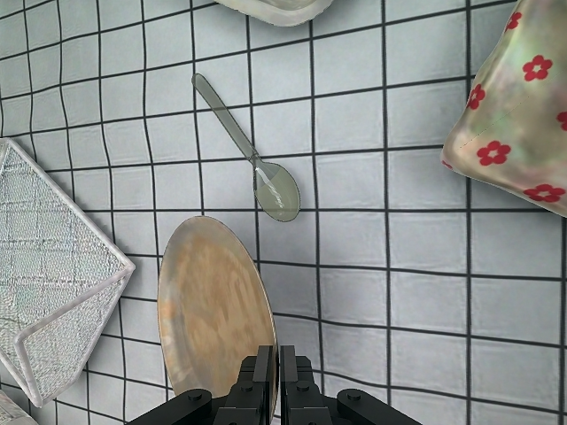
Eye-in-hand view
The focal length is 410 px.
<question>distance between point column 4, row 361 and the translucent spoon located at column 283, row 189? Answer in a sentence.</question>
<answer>The 3D distance between point column 4, row 361 and the translucent spoon located at column 283, row 189 comes to 306 millimeters.</answer>
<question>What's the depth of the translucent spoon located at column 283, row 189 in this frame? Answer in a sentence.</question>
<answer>The range from the camera to the translucent spoon located at column 283, row 189 is 287 millimeters.</answer>
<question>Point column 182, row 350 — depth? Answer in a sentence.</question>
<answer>The image puts point column 182, row 350 at a depth of 288 millimeters.</answer>
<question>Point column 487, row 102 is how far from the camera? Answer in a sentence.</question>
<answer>The depth of point column 487, row 102 is 202 millimeters.</answer>
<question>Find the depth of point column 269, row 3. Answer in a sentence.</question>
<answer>The camera is separated from point column 269, row 3 by 261 millimeters.</answer>
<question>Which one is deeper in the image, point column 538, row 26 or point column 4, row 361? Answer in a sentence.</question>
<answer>Seen from the camera, of point column 4, row 361 and point column 538, row 26 the further one is point column 4, row 361.</answer>
